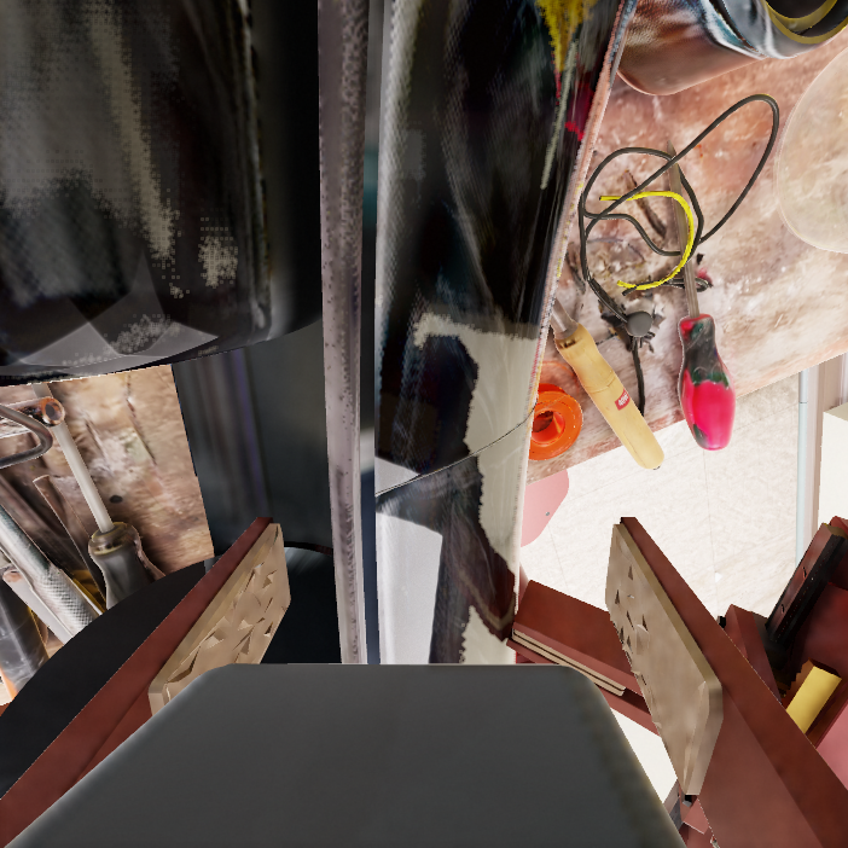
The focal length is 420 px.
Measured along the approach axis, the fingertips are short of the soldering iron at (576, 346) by 6.7 inches.
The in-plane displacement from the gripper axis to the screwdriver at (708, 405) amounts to 6.7 inches to the right and 1.0 inches down.
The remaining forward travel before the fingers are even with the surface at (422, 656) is 0.3 inches.
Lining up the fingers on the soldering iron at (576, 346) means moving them 2.9 inches to the right and 0.7 inches up.
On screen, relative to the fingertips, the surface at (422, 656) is lower.
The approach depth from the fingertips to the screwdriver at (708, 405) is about 7.4 inches.
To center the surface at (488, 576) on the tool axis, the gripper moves 0.5 inches to the right and 1.0 inches down.
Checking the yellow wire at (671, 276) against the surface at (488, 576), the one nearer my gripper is the surface at (488, 576).
